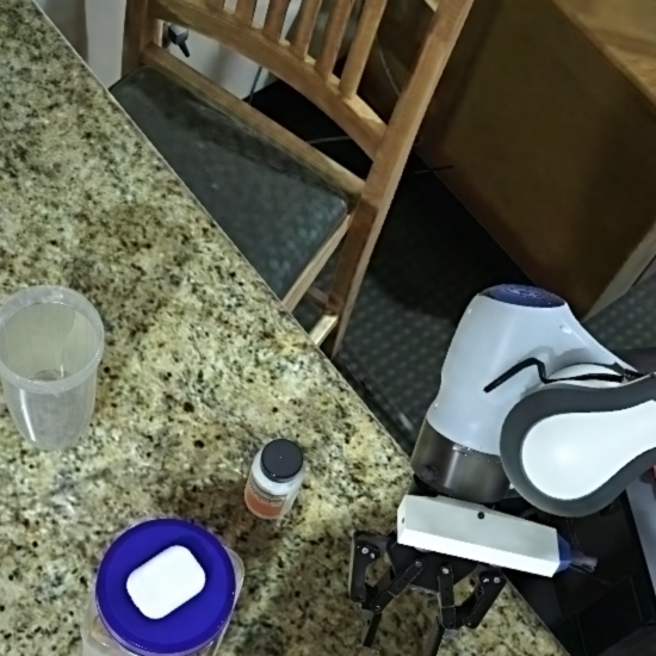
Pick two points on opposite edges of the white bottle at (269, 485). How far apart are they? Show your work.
Physical size ≈ 4.9 cm
Opposite edges: (248, 478), (296, 494)
Apparent size = sqrt((296 - 248)^2 + (494 - 478)^2) = 51 px
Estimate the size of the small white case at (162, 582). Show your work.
Physical size ≈ 5.9 cm
Opposite edges: (134, 602), (196, 561)
Apparent size = sqrt((196 - 134)^2 + (602 - 561)^2) = 74 px
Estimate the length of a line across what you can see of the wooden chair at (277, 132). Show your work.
Physical size ≈ 45.4 cm
Opposite edges: (120, 72), (399, 179)
Apparent size = sqrt((399 - 120)^2 + (179 - 72)^2) = 299 px
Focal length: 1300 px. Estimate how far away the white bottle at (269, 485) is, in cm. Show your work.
Depth = focal length * physical size / apparent size = 1300 * 4.9 / 51 = 124.9 cm
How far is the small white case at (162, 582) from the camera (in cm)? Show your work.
Depth = focal length * physical size / apparent size = 1300 * 5.9 / 74 = 103.6 cm
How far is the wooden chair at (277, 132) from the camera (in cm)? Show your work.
Depth = focal length * physical size / apparent size = 1300 * 45.4 / 299 = 197.4 cm
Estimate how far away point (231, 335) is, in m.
1.368
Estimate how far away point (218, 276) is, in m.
1.398
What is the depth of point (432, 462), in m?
1.084
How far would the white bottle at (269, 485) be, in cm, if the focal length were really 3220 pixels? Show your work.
Depth = focal length * physical size / apparent size = 3220 * 4.9 / 51 = 309.4 cm
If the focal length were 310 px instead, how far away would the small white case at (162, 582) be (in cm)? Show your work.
Depth = focal length * physical size / apparent size = 310 * 5.9 / 74 = 24.7 cm
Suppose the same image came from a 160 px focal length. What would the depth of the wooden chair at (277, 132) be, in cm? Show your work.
Depth = focal length * physical size / apparent size = 160 * 45.4 / 299 = 24.3 cm
